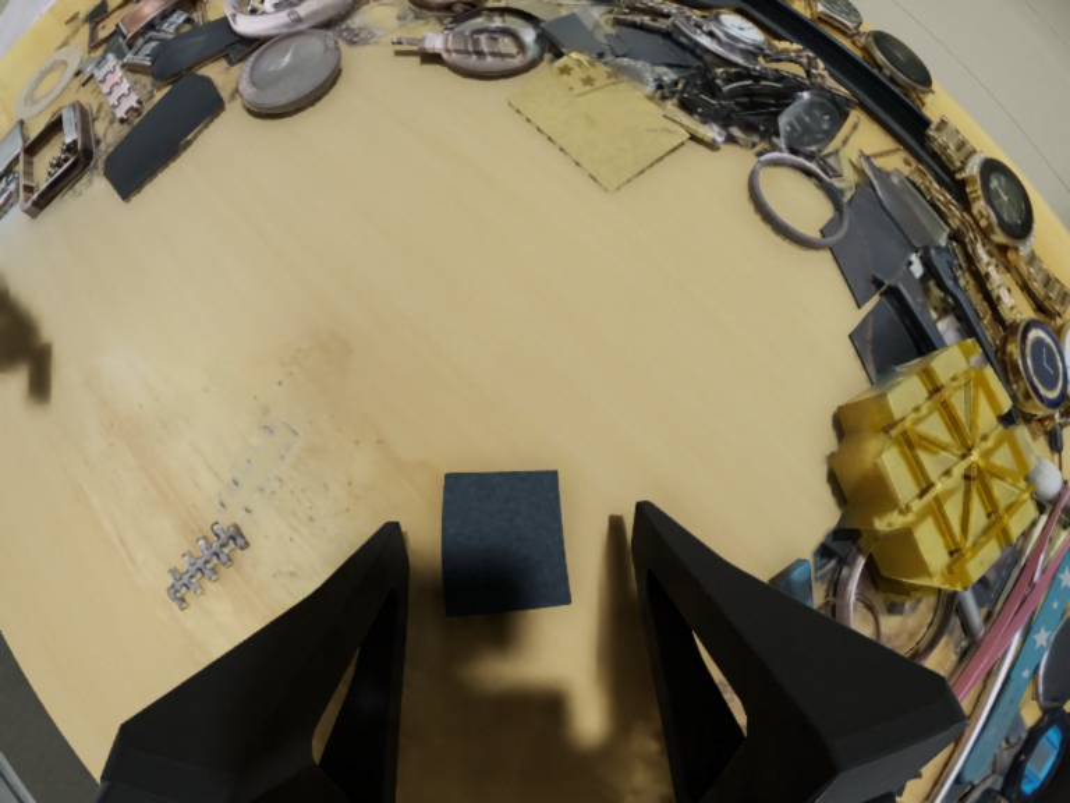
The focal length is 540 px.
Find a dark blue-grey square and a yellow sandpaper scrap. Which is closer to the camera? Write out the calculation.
Dark blue-grey square: at (479, 516), depth ≈ 12.6 cm
Yellow sandpaper scrap: at (599, 106), depth ≈ 15.0 cm
Comparison: 12.6 < 15.0
Closer to the camera: dark blue-grey square
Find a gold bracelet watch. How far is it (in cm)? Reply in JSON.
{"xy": [975, 190], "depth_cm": 13.8}
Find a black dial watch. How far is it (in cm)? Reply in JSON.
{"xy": [900, 71], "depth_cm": 15.7}
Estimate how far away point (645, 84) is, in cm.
15.2
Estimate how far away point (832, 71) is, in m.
0.16
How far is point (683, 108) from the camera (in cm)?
14.9
